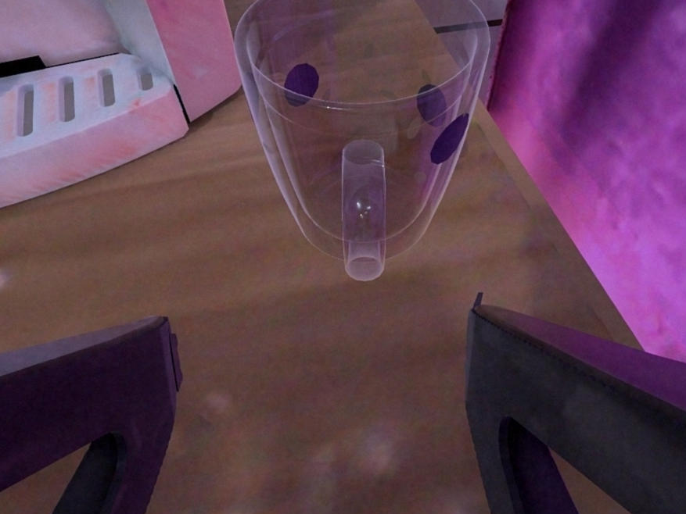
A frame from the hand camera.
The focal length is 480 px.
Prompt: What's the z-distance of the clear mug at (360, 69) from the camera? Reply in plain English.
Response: The clear mug at (360, 69) sits about 18.4 centimetres away.

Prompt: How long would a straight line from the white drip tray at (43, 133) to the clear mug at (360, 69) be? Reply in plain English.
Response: About 13.5 centimetres apart.

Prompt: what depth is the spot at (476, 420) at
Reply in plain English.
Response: Roughly 6.6 centimetres from the viewpoint.

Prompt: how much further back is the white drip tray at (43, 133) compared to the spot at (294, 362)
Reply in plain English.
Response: It's 3.6 centimetres deeper.

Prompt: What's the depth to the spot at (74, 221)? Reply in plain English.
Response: 20.9 centimetres from the camera.

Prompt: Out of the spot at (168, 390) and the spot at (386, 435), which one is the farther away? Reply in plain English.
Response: Probably the spot at (386, 435).

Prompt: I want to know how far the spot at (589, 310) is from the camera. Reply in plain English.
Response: Approximately 17.4 centimetres.

